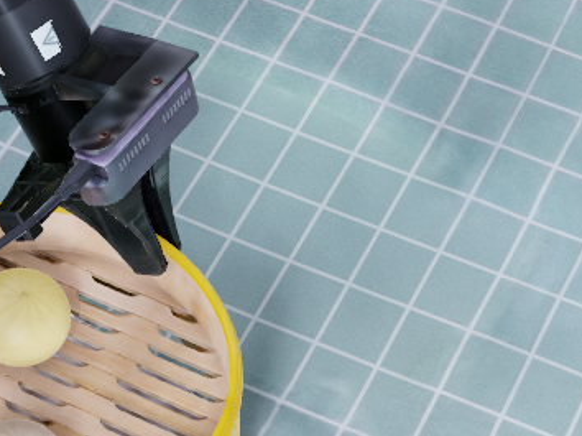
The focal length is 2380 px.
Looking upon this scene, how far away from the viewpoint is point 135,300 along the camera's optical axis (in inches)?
51.74

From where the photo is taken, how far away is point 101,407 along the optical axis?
1.27m

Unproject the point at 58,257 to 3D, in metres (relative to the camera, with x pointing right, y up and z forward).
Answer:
(-0.130, -0.022, 1.330)

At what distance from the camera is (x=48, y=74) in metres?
1.22

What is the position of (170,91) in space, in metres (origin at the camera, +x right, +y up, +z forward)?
(-0.060, 0.063, 1.192)

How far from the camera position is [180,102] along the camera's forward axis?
3.920 feet

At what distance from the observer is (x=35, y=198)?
4.018ft

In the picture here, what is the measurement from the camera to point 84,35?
48.35 inches

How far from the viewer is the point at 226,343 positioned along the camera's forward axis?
1.26 metres

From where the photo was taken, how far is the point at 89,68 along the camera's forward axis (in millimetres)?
1221

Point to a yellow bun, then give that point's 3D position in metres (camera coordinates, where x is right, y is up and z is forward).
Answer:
[15, 298], at (-0.146, -0.043, 1.260)
